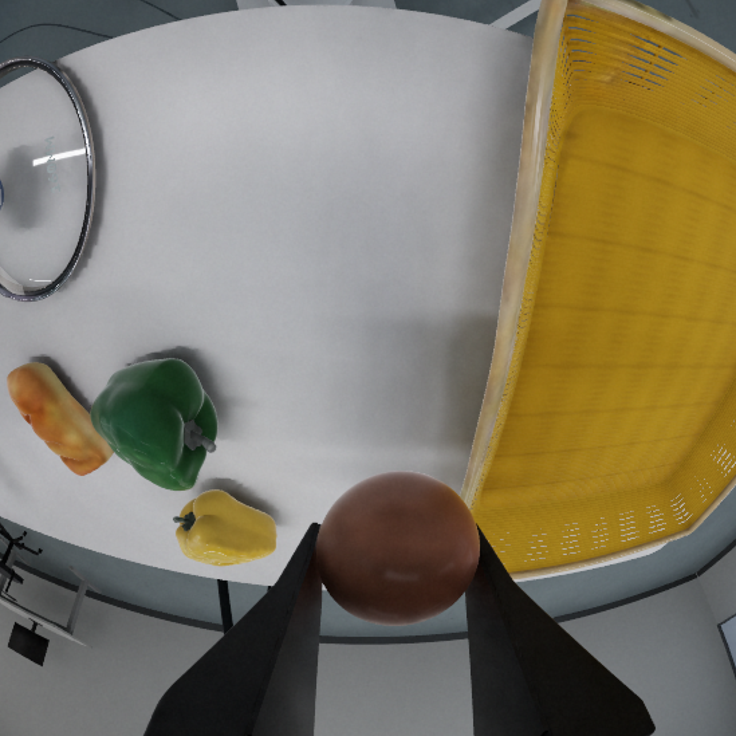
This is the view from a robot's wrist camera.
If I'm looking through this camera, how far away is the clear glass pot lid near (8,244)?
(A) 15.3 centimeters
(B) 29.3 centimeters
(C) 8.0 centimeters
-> (A) 15.3 centimeters
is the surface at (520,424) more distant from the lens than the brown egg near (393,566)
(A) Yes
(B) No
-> (A) Yes
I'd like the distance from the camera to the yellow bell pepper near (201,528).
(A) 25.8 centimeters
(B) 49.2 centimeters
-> (A) 25.8 centimeters
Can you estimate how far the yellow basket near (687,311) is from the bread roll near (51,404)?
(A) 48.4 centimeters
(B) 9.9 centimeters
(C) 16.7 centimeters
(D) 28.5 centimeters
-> (A) 48.4 centimeters
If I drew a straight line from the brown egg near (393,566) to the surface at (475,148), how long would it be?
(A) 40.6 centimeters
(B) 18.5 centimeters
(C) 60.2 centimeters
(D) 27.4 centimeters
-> (B) 18.5 centimeters
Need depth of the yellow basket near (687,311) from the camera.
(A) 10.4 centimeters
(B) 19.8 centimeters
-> (B) 19.8 centimeters
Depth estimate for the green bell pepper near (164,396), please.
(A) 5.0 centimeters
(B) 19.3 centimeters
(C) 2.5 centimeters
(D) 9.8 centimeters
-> (B) 19.3 centimeters
